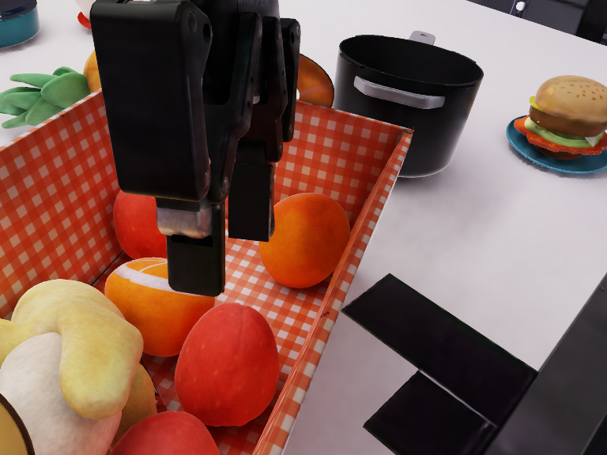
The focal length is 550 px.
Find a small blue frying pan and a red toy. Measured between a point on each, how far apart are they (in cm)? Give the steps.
Small blue frying pan: at (11, 28), depth ≈ 56.5 cm
Red toy: at (209, 388), depth ≈ 24.1 cm
Difference in the image plane ≈ 37.6 cm
Depth difference = 56.5 − 24.1 = 32.4 cm
Distance = √(difference in the image plane² + depth difference²) = √(37.6² + 32.4²) = 49.6 cm
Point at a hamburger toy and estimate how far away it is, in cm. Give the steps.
Pixel: (572, 122)
Edge pixels: (560, 75), (560, 159)
Apparent size = 159 − 75 = 84 px
Actual size ≈ 7.3 cm
Distance = focal length × actual size / apparent size = 550 × 7.3 / 84 = 47.8 cm
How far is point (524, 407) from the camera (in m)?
1.203
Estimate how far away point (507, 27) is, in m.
0.785
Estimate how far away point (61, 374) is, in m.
0.186
